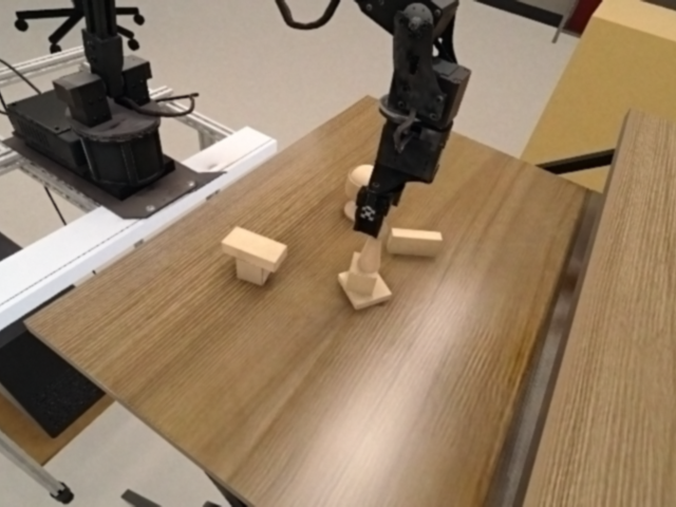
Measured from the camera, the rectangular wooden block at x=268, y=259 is 42.7 cm away.
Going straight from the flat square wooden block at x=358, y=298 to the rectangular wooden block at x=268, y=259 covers 10.2 cm.
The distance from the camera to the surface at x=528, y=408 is 39.8 cm.
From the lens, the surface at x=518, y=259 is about 53.7 cm away.
